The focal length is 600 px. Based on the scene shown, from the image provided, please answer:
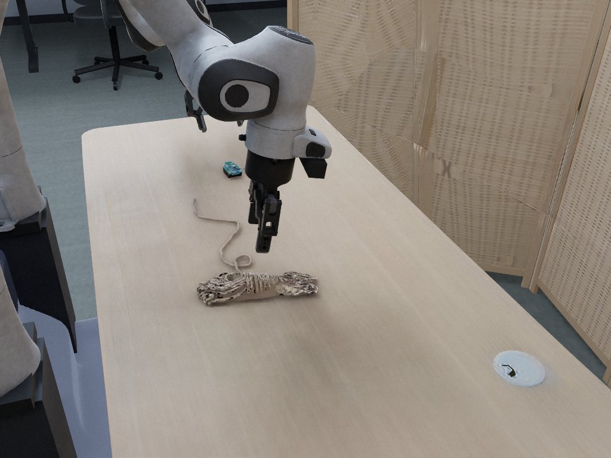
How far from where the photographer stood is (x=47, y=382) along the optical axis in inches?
36.46

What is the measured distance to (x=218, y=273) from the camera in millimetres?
1116

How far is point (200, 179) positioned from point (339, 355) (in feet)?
2.214

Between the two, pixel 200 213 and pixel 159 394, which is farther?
pixel 200 213

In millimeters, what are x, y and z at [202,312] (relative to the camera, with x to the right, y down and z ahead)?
(-174, 141, 1020)

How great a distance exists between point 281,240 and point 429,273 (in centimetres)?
30.1

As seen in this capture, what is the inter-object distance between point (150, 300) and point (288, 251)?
282 mm

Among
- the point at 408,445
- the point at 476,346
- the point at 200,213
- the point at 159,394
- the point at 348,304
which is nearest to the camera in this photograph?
the point at 408,445

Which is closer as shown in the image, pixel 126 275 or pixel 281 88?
pixel 281 88

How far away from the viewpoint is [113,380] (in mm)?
883

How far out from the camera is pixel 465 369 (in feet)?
2.991

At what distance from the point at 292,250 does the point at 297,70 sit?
0.439 metres

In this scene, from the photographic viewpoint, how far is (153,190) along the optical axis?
139.3cm

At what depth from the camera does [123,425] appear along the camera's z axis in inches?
32.03

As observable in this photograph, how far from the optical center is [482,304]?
1.047 m

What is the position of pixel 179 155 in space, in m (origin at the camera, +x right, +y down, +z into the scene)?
(-0.326, -0.189, 1.558)

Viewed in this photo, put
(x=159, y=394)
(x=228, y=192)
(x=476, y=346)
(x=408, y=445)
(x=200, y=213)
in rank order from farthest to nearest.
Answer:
(x=228, y=192) > (x=200, y=213) > (x=476, y=346) > (x=159, y=394) > (x=408, y=445)

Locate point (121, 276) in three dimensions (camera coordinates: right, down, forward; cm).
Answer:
(-33.7, 8.7, 110.5)

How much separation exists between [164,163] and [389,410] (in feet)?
3.045

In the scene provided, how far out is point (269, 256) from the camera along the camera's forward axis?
3.829 feet

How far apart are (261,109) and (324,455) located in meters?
0.467

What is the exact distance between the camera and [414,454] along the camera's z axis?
780 mm

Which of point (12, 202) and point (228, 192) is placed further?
point (228, 192)
